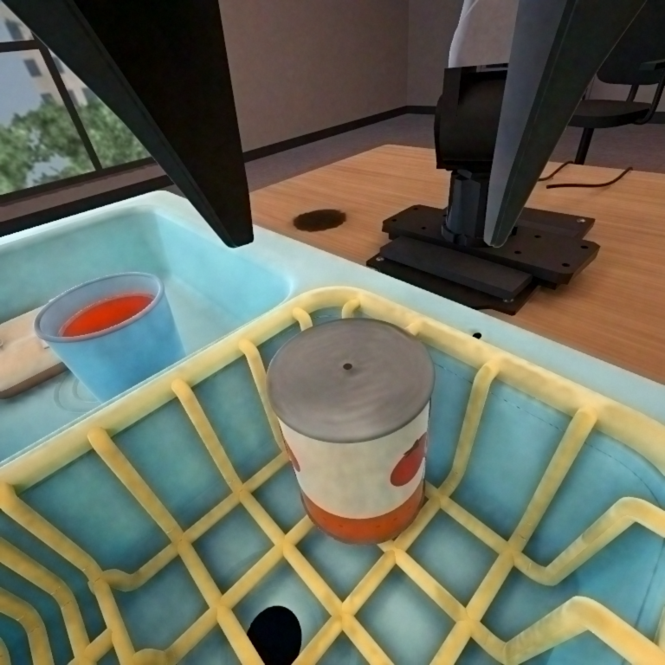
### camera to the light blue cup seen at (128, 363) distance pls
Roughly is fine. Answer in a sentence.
From where the picture was taken, the light blue cup seen at (128, 363) is about 15 centimeters away.

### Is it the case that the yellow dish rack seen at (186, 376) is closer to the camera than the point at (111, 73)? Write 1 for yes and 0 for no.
0

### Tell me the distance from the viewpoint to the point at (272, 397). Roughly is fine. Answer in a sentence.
Relative to the camera, the point at (272, 397) sits at a depth of 10 centimeters.

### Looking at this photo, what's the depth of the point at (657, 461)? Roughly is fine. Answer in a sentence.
The distance from the camera to the point at (657, 461) is 8 centimeters.

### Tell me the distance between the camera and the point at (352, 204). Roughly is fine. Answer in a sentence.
Relative to the camera, the point at (352, 204) sits at a depth of 54 centimeters.

